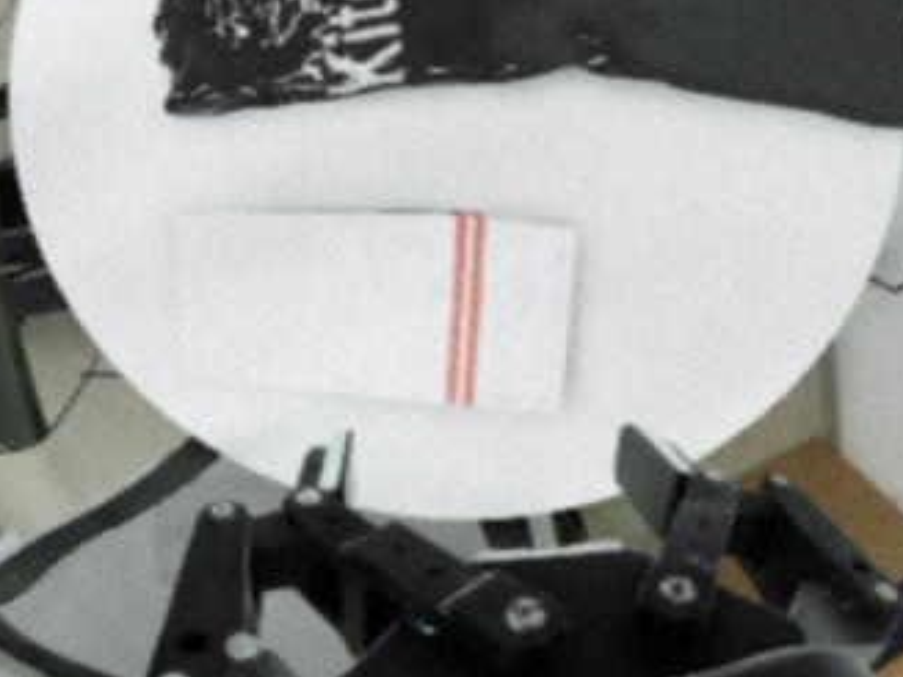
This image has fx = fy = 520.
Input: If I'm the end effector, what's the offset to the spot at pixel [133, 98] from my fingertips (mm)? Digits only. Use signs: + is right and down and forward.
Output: -263, -190, +282
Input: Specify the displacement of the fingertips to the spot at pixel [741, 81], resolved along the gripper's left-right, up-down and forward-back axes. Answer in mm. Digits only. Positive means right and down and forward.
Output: +236, -193, +182
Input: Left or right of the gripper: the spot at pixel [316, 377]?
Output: left
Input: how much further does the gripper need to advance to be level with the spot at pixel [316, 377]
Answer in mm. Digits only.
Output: 243
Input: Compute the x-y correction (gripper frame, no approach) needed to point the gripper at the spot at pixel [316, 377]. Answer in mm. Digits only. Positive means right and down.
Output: -92, +58
